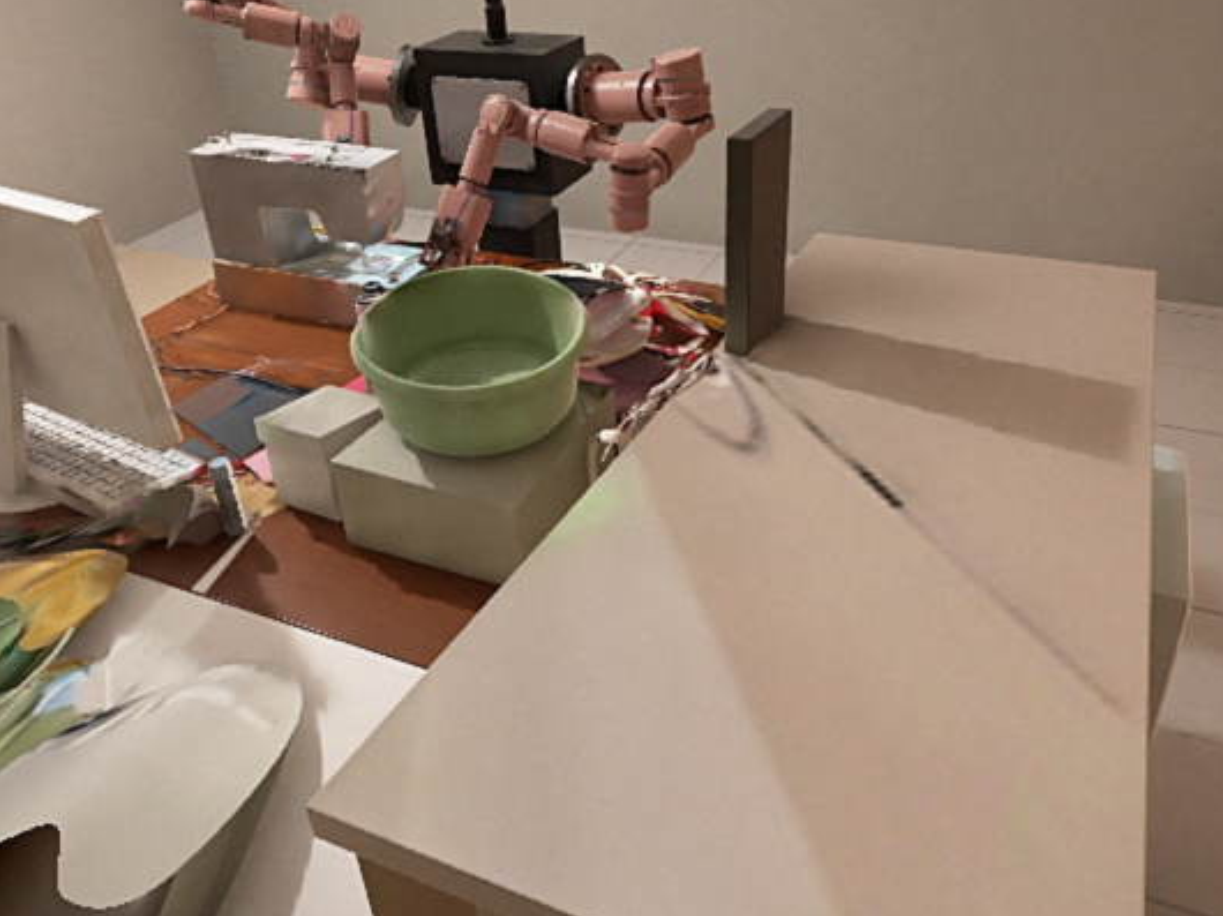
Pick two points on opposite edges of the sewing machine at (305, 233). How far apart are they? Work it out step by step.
Physical size ≈ 31.3 cm
Edge pixels: (298, 318), (314, 140)
Size in pixels = √((314 − 298)² + (318 − 140)²) = 179 px
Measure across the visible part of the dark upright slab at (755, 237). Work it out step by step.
Physical size ≈ 26.8 cm
Edge pixels: (752, 348), (760, 113)
Size in pixels = √((760 − 752)² + (348 − 113)²) = 235 px
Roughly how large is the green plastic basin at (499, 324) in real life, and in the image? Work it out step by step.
Physical size ≈ 26.1 cm
Edge pixels: (353, 359), (579, 359)
Size in pixels = 579 − 353 = 226 px
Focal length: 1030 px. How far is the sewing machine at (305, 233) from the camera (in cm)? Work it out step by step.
Depth = focal length × physical size ÷ size in pixels = 1030 × 31.3 ÷ 179 = 180.1 cm
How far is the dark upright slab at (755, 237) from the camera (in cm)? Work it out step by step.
Depth = focal length × physical size ÷ size in pixels = 1030 × 26.8 ÷ 235 = 117.5 cm
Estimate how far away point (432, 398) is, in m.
1.131
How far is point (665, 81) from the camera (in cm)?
182.3
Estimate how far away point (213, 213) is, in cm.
182.1
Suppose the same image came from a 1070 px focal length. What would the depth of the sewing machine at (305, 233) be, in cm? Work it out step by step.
Depth = focal length × physical size ÷ size in pixels = 1070 × 31.3 ÷ 179 = 187.1 cm
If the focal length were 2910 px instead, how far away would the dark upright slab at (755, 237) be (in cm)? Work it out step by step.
Depth = focal length × physical size ÷ size in pixels = 2910 × 26.8 ÷ 235 = 331.9 cm
